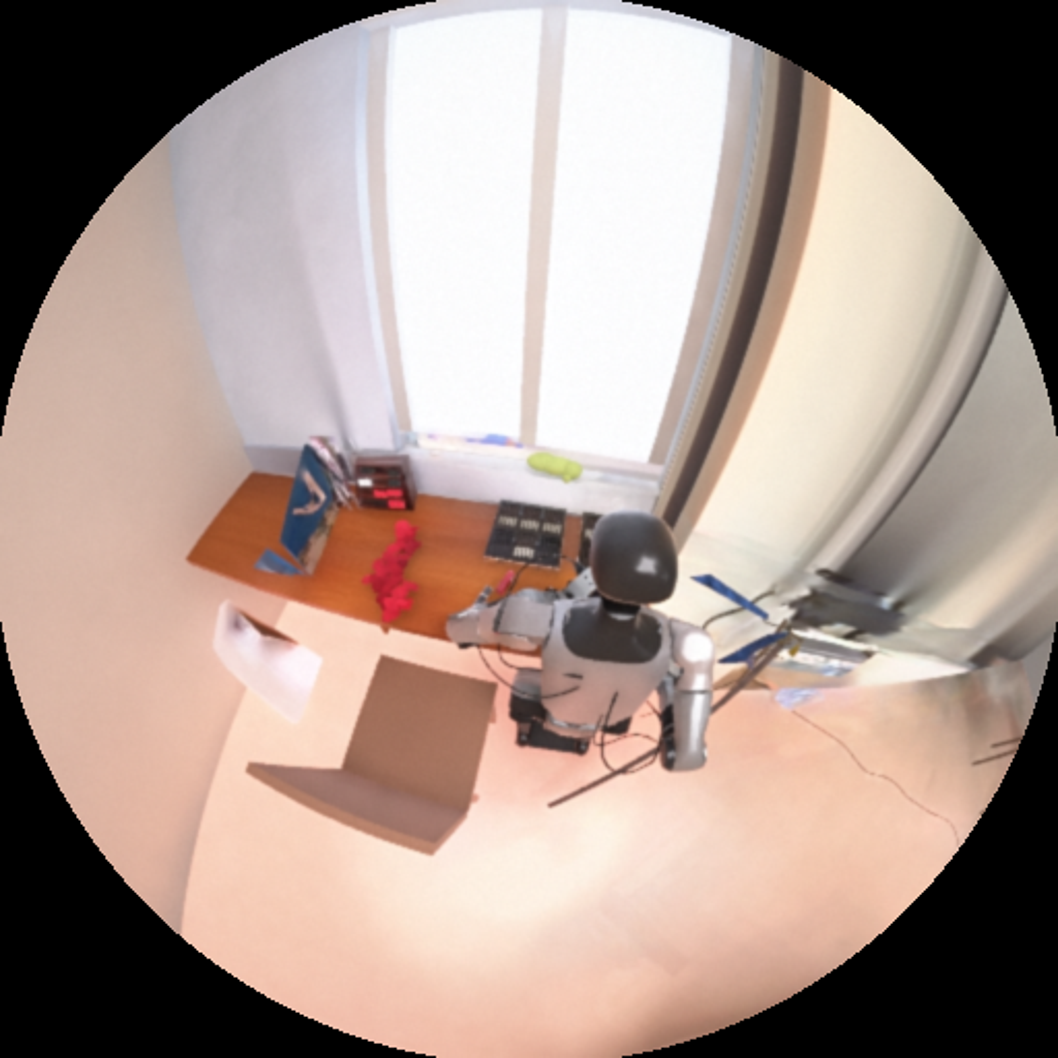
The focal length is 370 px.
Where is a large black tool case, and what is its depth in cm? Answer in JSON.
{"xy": [499, 538], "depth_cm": 112.8}
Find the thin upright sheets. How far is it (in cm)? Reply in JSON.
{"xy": [341, 494], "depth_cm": 118.7}
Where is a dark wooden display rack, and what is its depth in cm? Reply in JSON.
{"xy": [375, 472], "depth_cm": 112.3}
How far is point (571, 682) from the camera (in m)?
0.545
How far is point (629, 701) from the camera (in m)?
0.571
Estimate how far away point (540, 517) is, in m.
1.194
